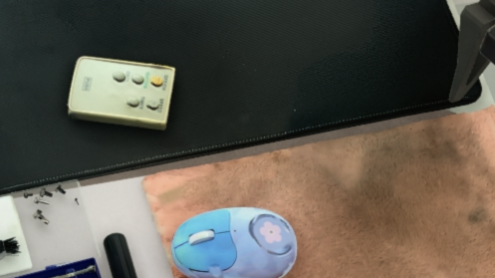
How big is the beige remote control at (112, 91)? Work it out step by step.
Physical span: about 7.8 cm
Edges: (70, 86), (170, 98)
Span in the image = sqrt((170 - 70)^2 + (98 - 86)^2) = 101 px
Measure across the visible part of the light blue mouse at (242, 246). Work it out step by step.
Physical span: about 9.3 cm
Edges: (170, 246), (296, 246)
Span in the image = 296 - 170 = 126 px
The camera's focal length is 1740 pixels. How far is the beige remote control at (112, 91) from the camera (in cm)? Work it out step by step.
Distance = focal length * physical span / span in the image = 1740 * 7.8 / 101 = 134.4 cm
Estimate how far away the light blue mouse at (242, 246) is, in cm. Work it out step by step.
Distance = focal length * physical span / span in the image = 1740 * 9.3 / 126 = 128.4 cm
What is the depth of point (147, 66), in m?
1.365
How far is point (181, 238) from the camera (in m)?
1.277
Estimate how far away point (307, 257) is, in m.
1.301
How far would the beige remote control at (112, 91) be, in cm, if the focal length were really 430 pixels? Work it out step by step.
Distance = focal length * physical span / span in the image = 430 * 7.8 / 101 = 33.2 cm
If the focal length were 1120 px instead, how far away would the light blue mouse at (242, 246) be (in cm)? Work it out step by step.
Distance = focal length * physical span / span in the image = 1120 * 9.3 / 126 = 82.7 cm
